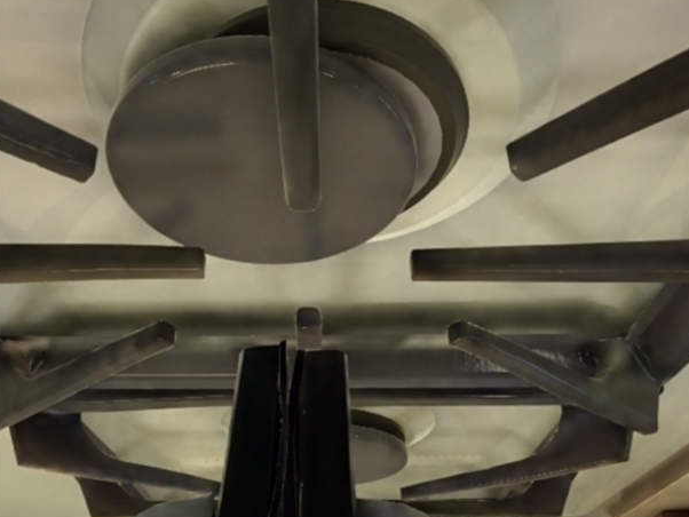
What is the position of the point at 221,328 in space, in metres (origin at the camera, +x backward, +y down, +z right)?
(-0.256, 0.028, -0.048)

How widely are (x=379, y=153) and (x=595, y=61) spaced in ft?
0.179

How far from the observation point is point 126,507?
32.5 cm

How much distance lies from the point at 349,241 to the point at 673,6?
3.50 inches

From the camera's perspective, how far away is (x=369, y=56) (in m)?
0.134

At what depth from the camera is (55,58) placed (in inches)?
5.85

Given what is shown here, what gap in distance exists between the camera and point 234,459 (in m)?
0.085

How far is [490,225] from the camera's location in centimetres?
20.5

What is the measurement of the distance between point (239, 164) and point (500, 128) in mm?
63

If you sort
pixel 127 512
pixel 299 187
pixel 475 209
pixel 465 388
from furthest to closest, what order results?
pixel 127 512
pixel 465 388
pixel 475 209
pixel 299 187

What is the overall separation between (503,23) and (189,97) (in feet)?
0.216

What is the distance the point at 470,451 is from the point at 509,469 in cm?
11.7

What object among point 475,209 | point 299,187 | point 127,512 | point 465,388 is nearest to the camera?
point 299,187

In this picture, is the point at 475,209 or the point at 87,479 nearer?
the point at 475,209

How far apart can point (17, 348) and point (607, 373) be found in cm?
19.9

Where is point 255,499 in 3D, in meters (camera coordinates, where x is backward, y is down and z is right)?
(-0.080, 0.030, -0.011)

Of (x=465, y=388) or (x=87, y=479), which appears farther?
(x=87, y=479)

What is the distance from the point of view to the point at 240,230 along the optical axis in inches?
6.65

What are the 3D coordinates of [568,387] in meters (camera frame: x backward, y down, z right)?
(-0.195, 0.038, 0.066)

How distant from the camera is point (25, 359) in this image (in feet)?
0.729

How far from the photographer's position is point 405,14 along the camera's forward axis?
5.31 inches

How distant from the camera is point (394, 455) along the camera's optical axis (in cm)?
32.6
